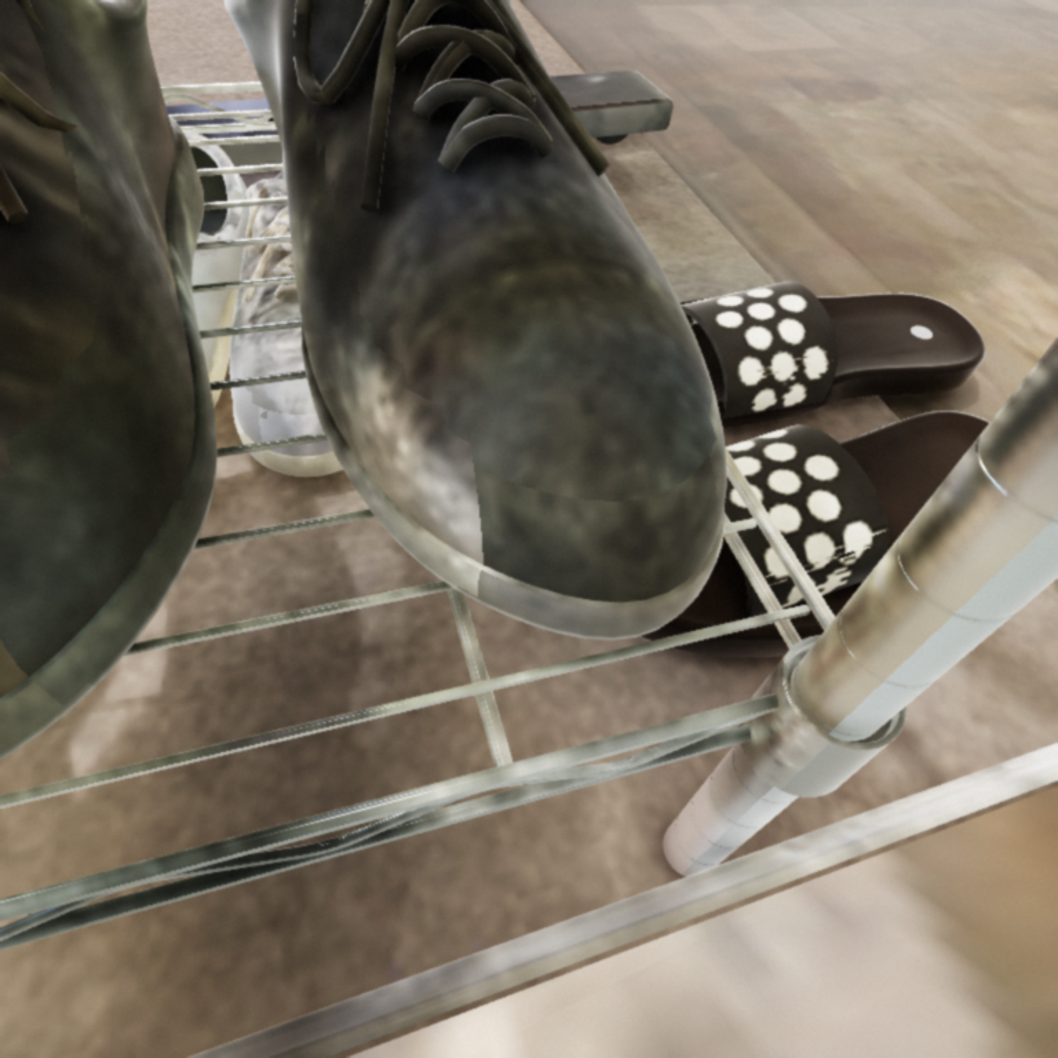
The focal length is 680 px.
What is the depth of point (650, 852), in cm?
27.8
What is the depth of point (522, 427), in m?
0.137
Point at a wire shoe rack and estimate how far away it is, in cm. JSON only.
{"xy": [945, 557], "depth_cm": 11.1}
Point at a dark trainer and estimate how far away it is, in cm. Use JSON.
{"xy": [559, 374], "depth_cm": 13.9}
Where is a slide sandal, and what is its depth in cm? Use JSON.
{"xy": [790, 350], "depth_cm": 41.2}
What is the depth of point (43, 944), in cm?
24.6
